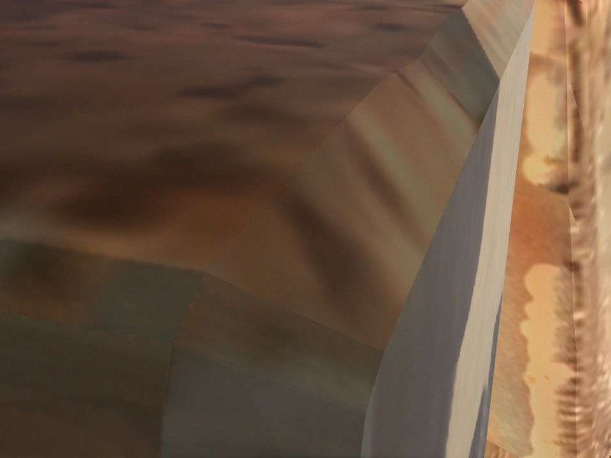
I want to know how far the spot at pixel (510, 90) is from the camera. [mm] Reply in plain English.
The spot at pixel (510, 90) has a depth from the camera of 70 mm.
Compute the depth of the spot at pixel (601, 278) in camera coordinates. [mm] Reply in plain English.
The depth of the spot at pixel (601, 278) is 265 mm.
Let me know the depth of the spot at pixel (421, 298). [mm] Reply in plain English.
Measured from the camera, the spot at pixel (421, 298) is 30 mm away.
Estimate depth: the spot at pixel (130, 282). [mm] Reply in plain English.
From the look of it, the spot at pixel (130, 282) is 20 mm from the camera.
Please tell me the depth of the spot at pixel (123, 44) as seen from the camera. [mm] Reply in plain English.
Relative to the camera, the spot at pixel (123, 44) sits at a depth of 45 mm.
From the camera, how far is the spot at pixel (304, 4) (mm)? Reply in plain English.
The distance from the camera to the spot at pixel (304, 4) comes out to 62 mm.
How far apart, point to point, are the spot at pixel (601, 278) and the spot at pixel (510, 90) (mm)? Reply in plain English.
The vector from the spot at pixel (601, 278) to the spot at pixel (510, 90) has a length of 212 mm.
Compute the depth of the spot at pixel (395, 24) in camera coordinates. [mm] Reply in plain English.
Seen from the camera, the spot at pixel (395, 24) lies at a depth of 54 mm.
